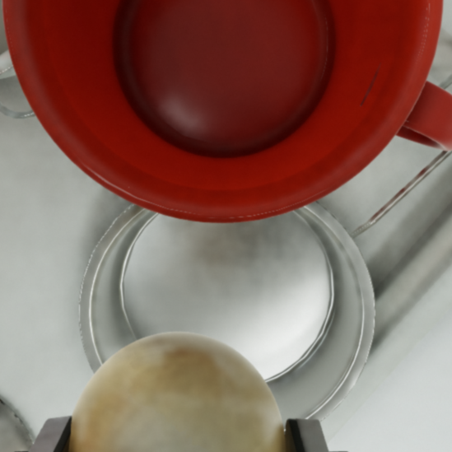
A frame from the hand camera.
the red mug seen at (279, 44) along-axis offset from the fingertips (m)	0.090
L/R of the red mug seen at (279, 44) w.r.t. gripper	right
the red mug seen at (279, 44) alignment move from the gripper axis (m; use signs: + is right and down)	[0.029, -0.093]
